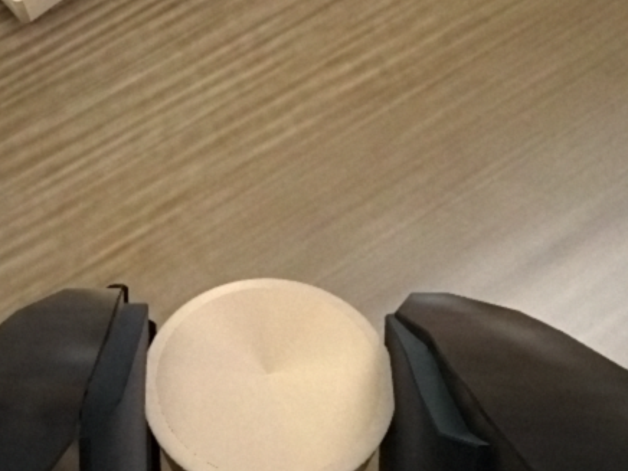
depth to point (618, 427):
2.5 in.
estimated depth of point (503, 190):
7.8 in.
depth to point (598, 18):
8.4 in.
